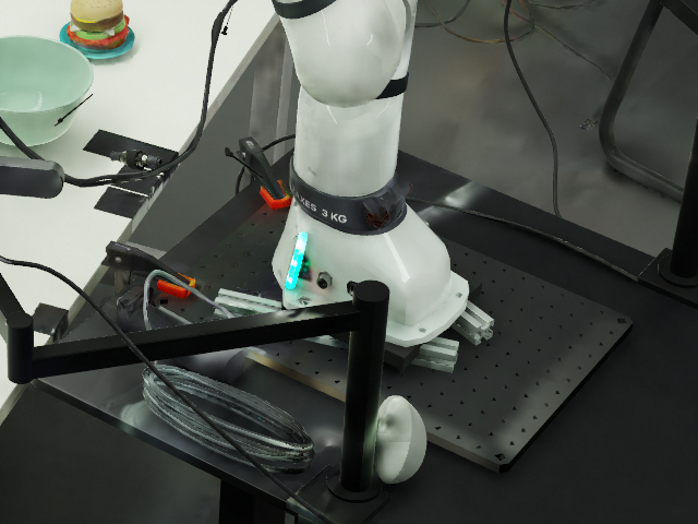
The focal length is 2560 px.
Input: Which is the more distant of the toy hamburger at (111, 24) and the white rounded shell at (400, 463)? Format: JSON
Output: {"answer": "toy hamburger"}
Input: I need to know: is the tomato slice at (75, 38) nearer the camera than the spot at pixel (100, 474) is? Format: JSON
Output: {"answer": true}
Input: i need the depth for the spot at pixel (65, 305)
(Unit: m) Format: JSON
Output: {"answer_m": 2.89}
